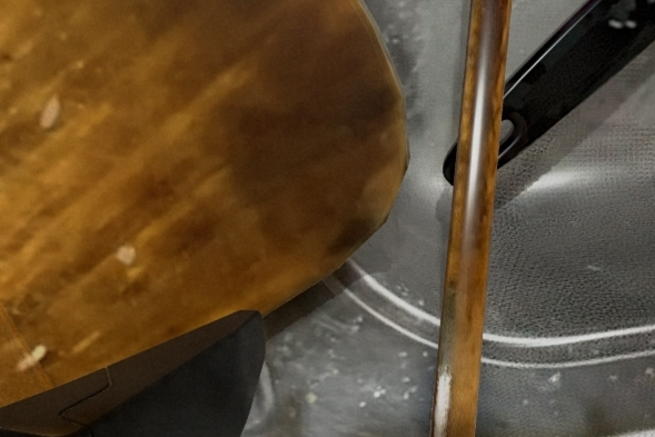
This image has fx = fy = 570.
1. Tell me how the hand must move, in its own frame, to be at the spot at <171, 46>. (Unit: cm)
Left 7.3 centimeters, then up 5.4 centimeters, then forward 4.7 centimeters.
